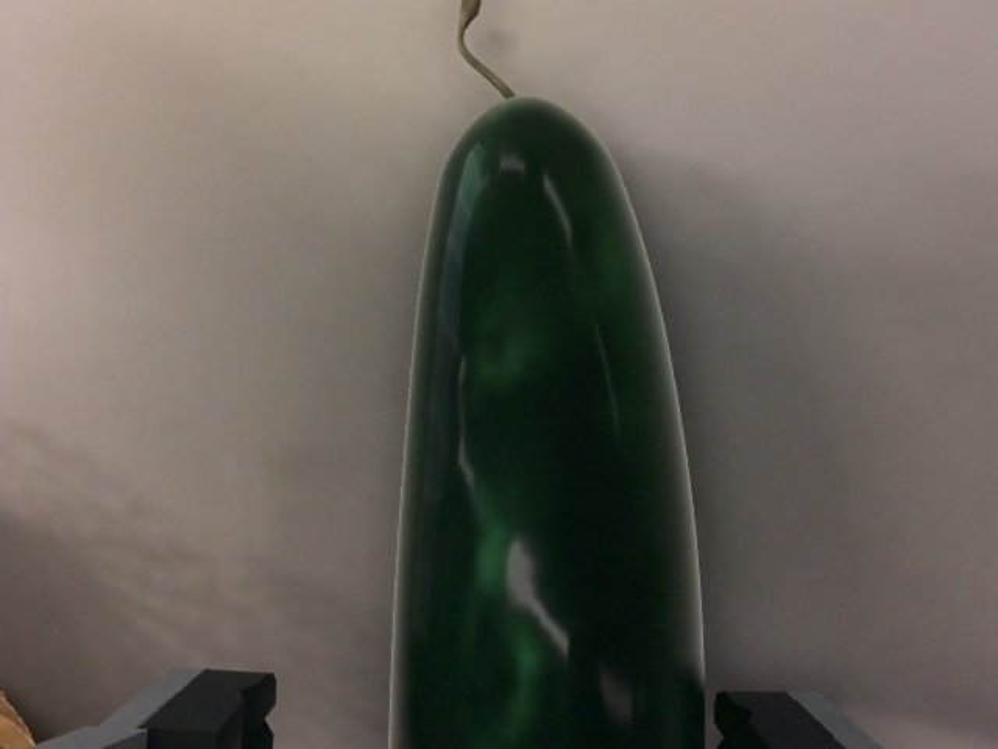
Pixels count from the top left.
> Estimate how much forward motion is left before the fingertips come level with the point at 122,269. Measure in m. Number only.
0.043
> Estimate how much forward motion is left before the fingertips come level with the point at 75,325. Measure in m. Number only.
0.046
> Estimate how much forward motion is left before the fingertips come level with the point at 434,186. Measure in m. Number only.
0.022
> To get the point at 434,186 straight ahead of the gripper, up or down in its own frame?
up
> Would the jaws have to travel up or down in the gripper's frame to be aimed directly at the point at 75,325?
up
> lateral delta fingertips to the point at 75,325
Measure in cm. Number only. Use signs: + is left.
+10.6
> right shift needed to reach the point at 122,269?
No.
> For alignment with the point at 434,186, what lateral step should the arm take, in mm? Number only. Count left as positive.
+13
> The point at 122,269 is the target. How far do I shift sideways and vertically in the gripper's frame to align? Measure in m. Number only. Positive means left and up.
+0.092, +0.083
